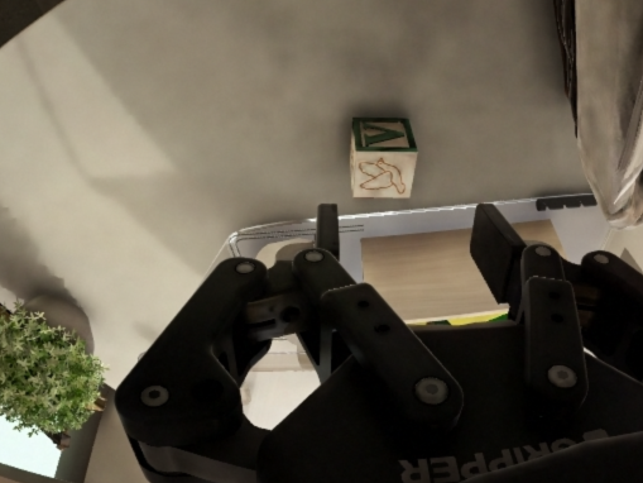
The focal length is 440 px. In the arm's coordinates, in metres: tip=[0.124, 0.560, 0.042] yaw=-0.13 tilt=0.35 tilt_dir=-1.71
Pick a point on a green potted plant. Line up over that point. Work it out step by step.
Green potted plant: pixel (25, 363)
Going straight down, the gripper lands at: (383, 114)
Error right in the picture ≈ -0.257 m
Error up in the picture ≈ -0.157 m
Picture right, in the arm's axes = (cos(yaw), sin(yaw)) = (cos(-0.13), sin(-0.13)) = (0.992, -0.130)
Picture up, in the arm's axes = (-sin(yaw), cos(yaw)) = (0.130, 0.992)
Move = error right * picture right + error up * picture up = -0.257 * (0.992, -0.130) + (-0.157) * (0.130, 0.992) = (-0.275, -0.122) m
Target = tip + move = (0.124, 0.560) + (-0.275, -0.122) = (-0.151, 0.438) m
Distance to move = sqrt((-0.275)^2 + (-0.122)^2) = 0.301 m
Lined up to begin with (within 0.02 m)? 0.301 >= 0.02, so no
